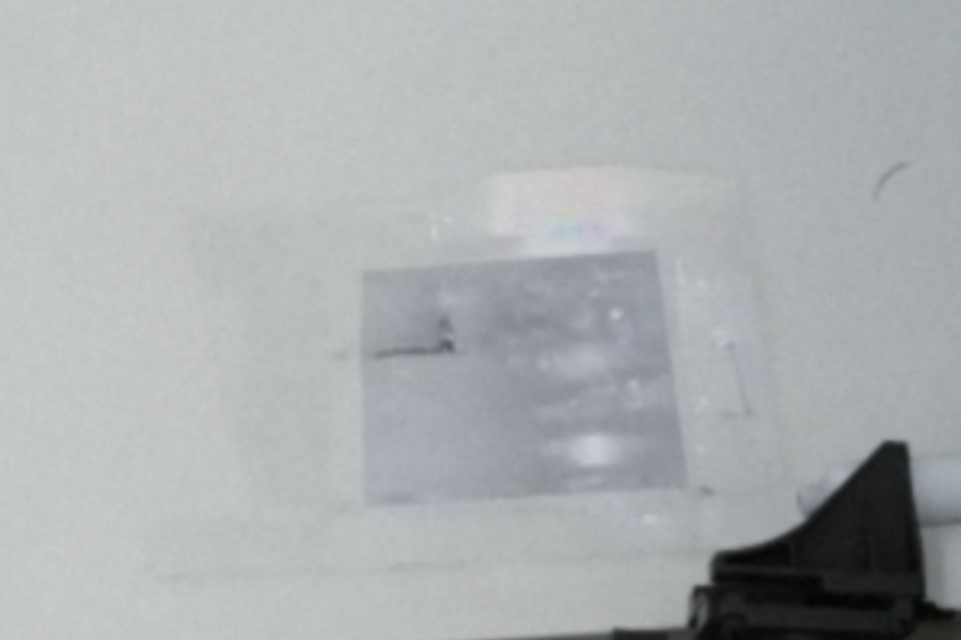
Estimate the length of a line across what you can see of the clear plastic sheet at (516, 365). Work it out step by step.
Real span ≈ 31.2 cm
Endpoints: (225, 383), (761, 350)
Apparent span = √((761 − 225)² + (383 − 350)²) = 537 px
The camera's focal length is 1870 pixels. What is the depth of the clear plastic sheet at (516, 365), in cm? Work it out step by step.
Depth = focal length × real span / apparent span = 1870 × 31.2 / 537 = 108.6 cm
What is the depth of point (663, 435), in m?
1.07
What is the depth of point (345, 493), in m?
1.06
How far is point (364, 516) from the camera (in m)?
1.06
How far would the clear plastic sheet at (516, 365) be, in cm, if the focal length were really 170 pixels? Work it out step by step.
Depth = focal length × real span / apparent span = 170 × 31.2 / 537 = 9.9 cm
